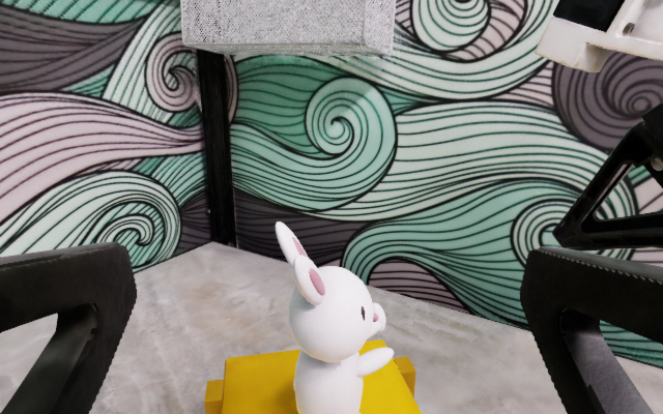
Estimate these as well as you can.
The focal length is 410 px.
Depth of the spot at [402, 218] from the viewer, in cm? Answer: About 53.9 cm.
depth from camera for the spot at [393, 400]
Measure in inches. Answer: The depth is 8.5 in.
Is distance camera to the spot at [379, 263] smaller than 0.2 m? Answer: no
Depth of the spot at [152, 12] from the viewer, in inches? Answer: The camera is 21.7 in from the spot at [152, 12].
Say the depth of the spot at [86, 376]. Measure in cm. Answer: I'd say 6.6 cm.
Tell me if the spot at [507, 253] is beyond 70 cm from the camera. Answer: no
